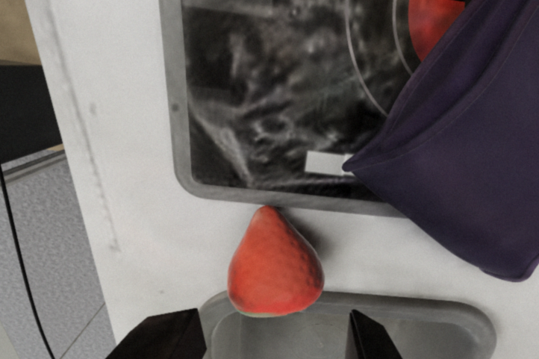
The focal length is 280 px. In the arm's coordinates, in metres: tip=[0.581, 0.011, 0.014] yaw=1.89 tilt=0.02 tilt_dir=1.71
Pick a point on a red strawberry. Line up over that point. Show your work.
Red strawberry: pixel (272, 266)
Going straight down, the gripper lands at: (274, 316)
Error right in the image ≈ 0.000 m
Error up in the image ≈ 0.019 m
Image right, in the arm's axes = (cos(yaw), sin(yaw)) = (cos(1.89), sin(1.89)) = (-0.314, 0.949)
Image up, in the arm's axes = (-sin(yaw), cos(yaw)) = (-0.949, -0.314)
Move = error right × image right + error up × image up = 0.000 × (-0.314, 0.949) + 0.019 × (-0.949, -0.314) = (-0.018, -0.006) m
Target = tip + move = (0.581, 0.011) + (-0.018, -0.006) = (0.563, 0.005) m
Distance to move = √((-0.018)² + (-0.006)²) = 0.019 m
Already lined up (within 0.02 m)? 0.019 < 0.02, so yes
